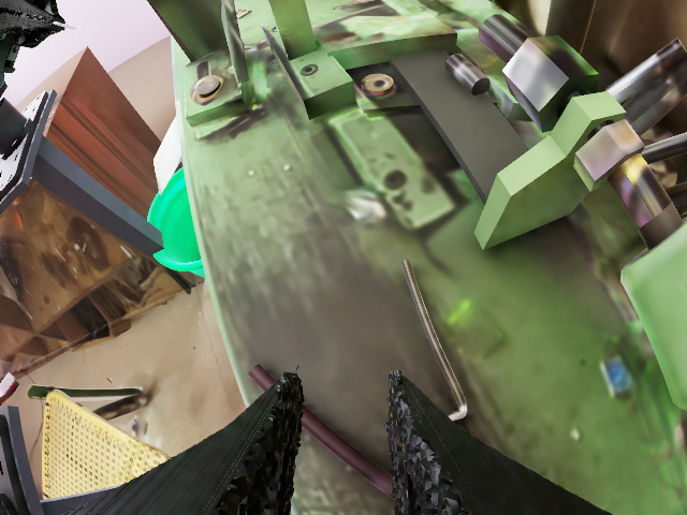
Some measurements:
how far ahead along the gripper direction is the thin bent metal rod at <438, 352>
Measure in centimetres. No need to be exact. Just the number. 4
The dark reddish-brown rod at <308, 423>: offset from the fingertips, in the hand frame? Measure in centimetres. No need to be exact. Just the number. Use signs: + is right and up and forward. (-1, -4, 2)
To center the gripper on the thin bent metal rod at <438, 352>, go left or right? right
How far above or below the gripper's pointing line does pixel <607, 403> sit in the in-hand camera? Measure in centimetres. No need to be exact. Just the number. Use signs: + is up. -3
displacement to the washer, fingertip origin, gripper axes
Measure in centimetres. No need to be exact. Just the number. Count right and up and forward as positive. (2, 10, 14)
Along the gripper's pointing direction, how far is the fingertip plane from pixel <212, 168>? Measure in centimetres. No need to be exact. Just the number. 13
